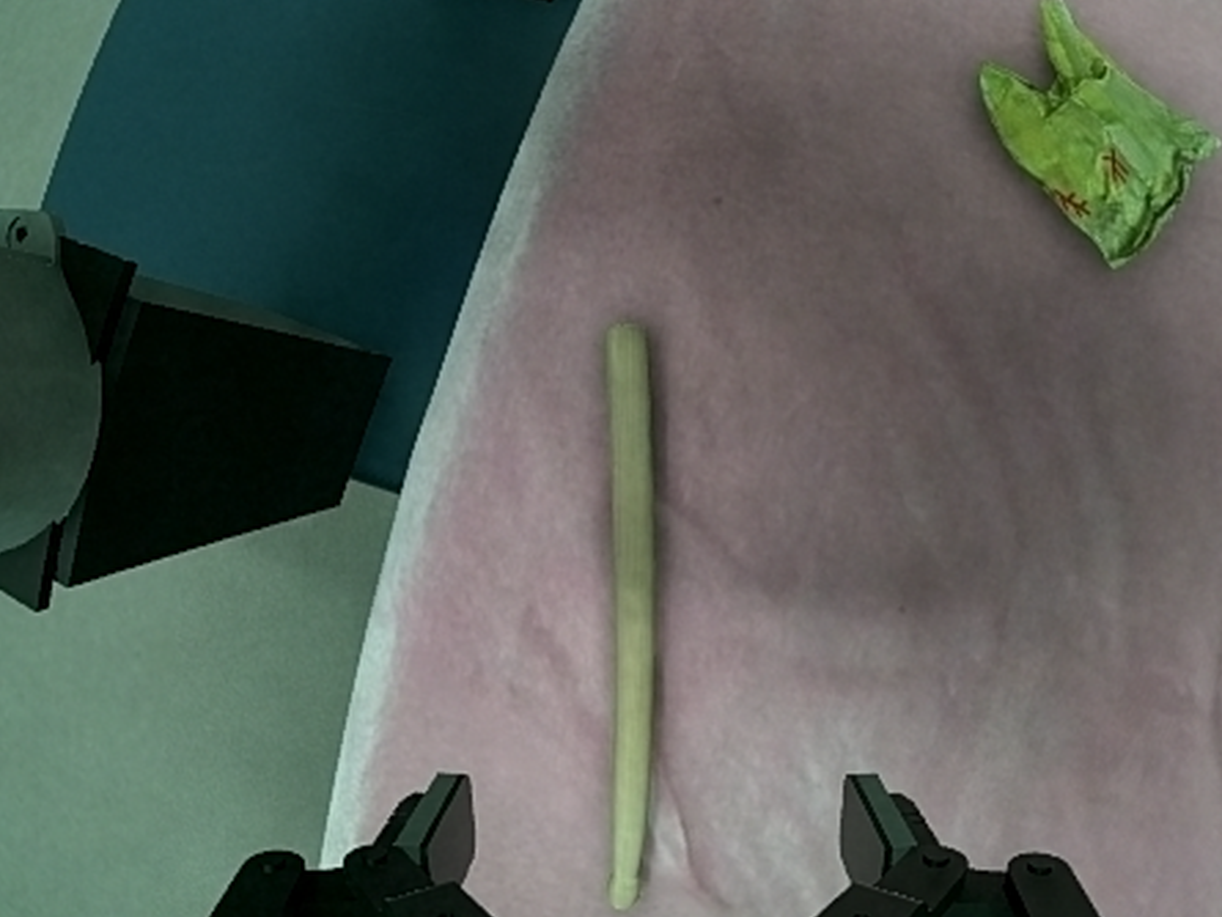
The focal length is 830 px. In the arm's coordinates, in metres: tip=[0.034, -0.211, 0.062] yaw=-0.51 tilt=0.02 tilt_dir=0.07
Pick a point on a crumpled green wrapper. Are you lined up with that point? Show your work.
Crumpled green wrapper: at (1108, 119)
Spot straight below the gripper: (653, 652)
Gap right in the image ≈ 0.181 m
Gap up in the image ≈ 0.213 m
Image right, in the arm's axes = (cos(yaw), sin(yaw)) = (cos(-0.51), sin(-0.51)) = (0.873, -0.488)
Image up, in the arm's axes = (-sin(yaw), cos(yaw)) = (0.488, 0.873)
Move = gap right × image right + gap up × image up = 0.181 × (0.873, -0.488) + 0.213 × (0.488, 0.873) = (0.262, 0.098) m
Target = tip + move = (0.034, -0.211) + (0.262, 0.098) = (0.296, -0.113) m
Length of the move = √(0.262² + 0.098²) = 0.280 m
Lined up (within 0.02 m)? 0.280 ≥ 0.02, so no
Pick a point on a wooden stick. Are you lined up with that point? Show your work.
Wooden stick: at (619, 377)
Spot straight below the gripper: (653, 652)
Gap right in the image ≈ -0.012 m
Gap up in the image ≈ 0.103 m
Image right, in the arm's axes = (cos(yaw), sin(yaw)) = (cos(-0.51), sin(-0.51)) = (0.873, -0.488)
Image up, in the arm's axes = (-sin(yaw), cos(yaw)) = (0.488, 0.873)
Move = gap right × image right + gap up × image up = -0.012 × (0.873, -0.488) + 0.103 × (0.488, 0.873) = (0.040, 0.096) m
Target = tip + move = (0.034, -0.211) + (0.040, 0.096) = (0.074, -0.115) m
Length of the move = √(0.040² + 0.096²) = 0.104 m
Lined up (within 0.02 m)? 0.104 ≥ 0.02, so no
